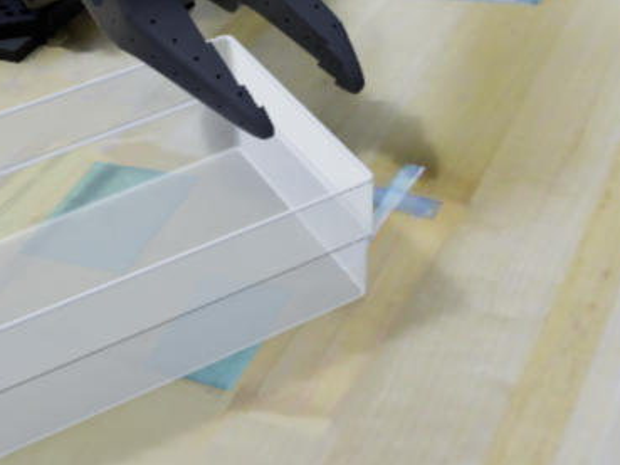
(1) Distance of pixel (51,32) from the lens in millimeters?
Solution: I'd say 581 millimetres.
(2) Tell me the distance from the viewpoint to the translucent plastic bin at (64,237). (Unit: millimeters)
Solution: It's about 455 millimetres away.
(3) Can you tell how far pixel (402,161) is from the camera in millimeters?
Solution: That's 471 millimetres.
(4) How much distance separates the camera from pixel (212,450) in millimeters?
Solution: About 366 millimetres from the camera.
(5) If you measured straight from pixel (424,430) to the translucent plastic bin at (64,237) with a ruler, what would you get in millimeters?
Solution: Roughly 170 millimetres.
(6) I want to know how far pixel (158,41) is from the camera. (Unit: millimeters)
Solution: About 413 millimetres from the camera.
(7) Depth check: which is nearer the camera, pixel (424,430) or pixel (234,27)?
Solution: The nearer one is pixel (424,430).
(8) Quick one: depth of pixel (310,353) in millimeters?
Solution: Somewhere near 394 millimetres.
